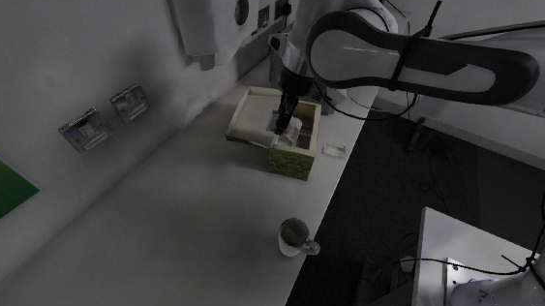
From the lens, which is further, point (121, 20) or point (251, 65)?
point (251, 65)

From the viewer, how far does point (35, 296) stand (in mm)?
547

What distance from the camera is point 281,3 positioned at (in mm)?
1123

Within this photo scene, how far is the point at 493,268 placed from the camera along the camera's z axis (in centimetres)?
76.7

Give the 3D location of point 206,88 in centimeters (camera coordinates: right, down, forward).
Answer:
(-24.4, -24.3, 90.7)

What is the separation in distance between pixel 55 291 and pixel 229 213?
1.330ft

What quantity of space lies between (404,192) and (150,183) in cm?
178.4

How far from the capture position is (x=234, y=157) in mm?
816

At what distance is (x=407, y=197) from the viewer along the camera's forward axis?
1.799 meters

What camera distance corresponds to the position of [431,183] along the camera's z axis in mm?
1891

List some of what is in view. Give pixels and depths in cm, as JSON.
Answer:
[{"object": "mug", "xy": [294, 227], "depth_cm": 61.1}, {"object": "green box", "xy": [259, 113], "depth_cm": 79.0}]

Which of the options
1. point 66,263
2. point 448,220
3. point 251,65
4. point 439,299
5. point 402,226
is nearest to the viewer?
point 66,263

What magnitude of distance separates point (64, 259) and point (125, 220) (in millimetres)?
141

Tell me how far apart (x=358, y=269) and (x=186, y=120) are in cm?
131.8

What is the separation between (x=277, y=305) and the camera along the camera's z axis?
554mm

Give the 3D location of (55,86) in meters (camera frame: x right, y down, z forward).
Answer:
(-0.425, -0.131, 0.487)

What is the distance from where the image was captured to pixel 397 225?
1.651 meters

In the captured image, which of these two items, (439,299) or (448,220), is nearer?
(439,299)
